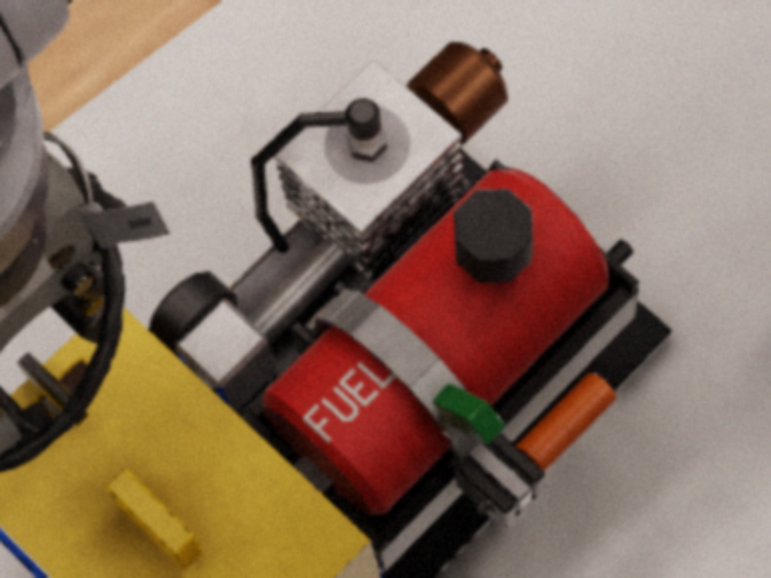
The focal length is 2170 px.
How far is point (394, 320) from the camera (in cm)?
78.8
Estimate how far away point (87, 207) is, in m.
0.611
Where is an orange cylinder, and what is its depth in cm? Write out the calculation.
Position in the image: (595, 402)
Opposite edges: (530, 459), (606, 383)
Span in the image = √((606 - 530)² + (459 - 383)²) = 107 px
Real span ≈ 4.2 cm
Depth = focal length · real span / span in the image = 2170 · 4.2 / 107 = 85.2 cm
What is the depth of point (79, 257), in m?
0.680
